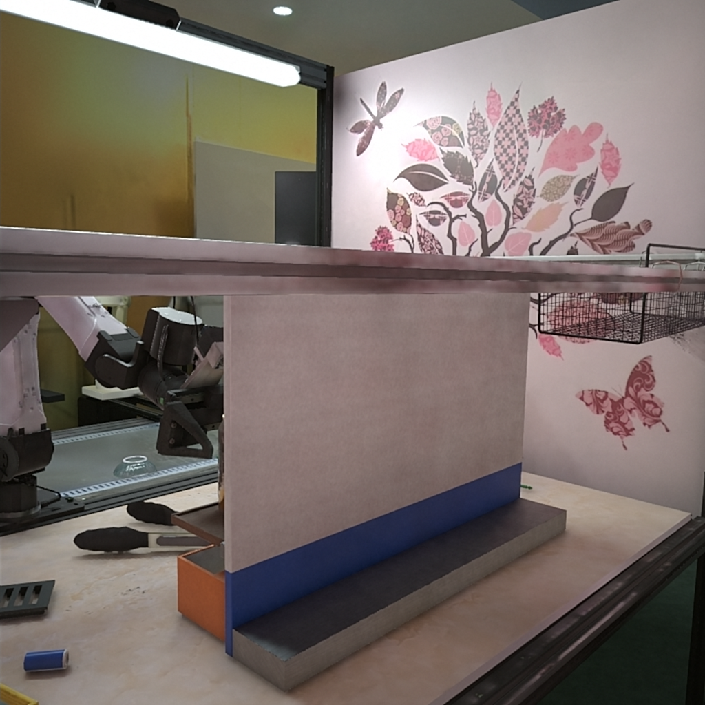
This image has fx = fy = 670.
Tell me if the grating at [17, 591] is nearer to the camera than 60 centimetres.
no
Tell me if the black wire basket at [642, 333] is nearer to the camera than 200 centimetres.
yes
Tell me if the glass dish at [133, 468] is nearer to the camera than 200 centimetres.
yes
